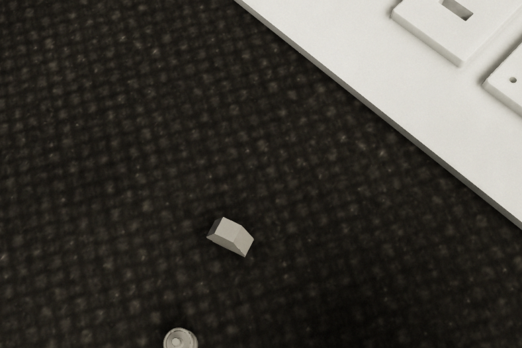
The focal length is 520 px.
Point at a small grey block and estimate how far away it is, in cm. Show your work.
Location: (237, 237)
Edge pixels: (212, 226), (250, 245)
Apparent size = √((250 - 212)² + (245 - 226)²) = 42 px
Actual size ≈ 2.1 cm
Distance from the camera = focal length × actual size / apparent size = 520 × 2.1 / 42 = 26.0 cm
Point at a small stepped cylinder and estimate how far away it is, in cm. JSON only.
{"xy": [186, 347], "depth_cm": 23.5}
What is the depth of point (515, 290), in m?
0.254
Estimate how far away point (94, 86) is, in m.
0.301
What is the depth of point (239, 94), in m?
0.296
